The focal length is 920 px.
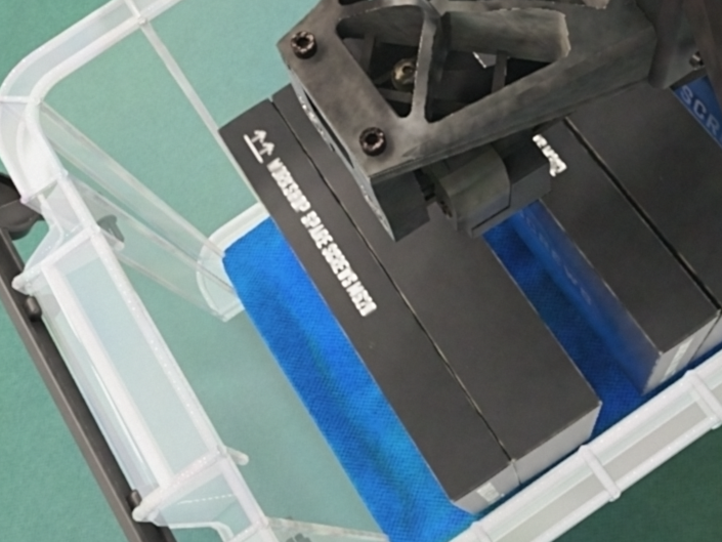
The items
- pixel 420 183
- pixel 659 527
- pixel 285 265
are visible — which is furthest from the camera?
pixel 285 265

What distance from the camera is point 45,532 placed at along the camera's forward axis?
1.291 feet

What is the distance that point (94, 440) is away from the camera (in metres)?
0.233

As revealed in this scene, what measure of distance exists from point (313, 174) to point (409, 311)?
2.18 inches

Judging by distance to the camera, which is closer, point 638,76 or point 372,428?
point 638,76

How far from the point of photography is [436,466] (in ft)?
0.857

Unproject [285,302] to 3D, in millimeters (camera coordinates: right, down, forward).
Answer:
(-31, 13, 378)

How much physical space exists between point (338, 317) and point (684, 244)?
103 millimetres

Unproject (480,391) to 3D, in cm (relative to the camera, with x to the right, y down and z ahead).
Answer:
(3.4, 3.5, 26.5)

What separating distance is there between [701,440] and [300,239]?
0.591ft

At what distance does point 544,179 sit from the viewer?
8.74 inches

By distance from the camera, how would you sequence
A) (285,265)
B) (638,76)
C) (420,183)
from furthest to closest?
1. (285,265)
2. (420,183)
3. (638,76)

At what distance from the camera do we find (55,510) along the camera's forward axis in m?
0.396

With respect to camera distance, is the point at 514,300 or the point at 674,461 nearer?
the point at 514,300

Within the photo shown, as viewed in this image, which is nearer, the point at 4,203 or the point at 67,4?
the point at 4,203

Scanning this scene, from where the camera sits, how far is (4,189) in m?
0.272

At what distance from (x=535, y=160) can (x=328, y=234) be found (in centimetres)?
9.1

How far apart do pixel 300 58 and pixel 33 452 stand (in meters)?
0.269

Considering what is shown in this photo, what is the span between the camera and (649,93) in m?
0.276

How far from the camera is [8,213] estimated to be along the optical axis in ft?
0.862

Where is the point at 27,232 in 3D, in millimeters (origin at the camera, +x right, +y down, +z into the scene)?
(-94, -11, 266)

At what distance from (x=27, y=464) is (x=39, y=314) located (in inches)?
7.30

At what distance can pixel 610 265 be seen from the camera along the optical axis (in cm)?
26.5
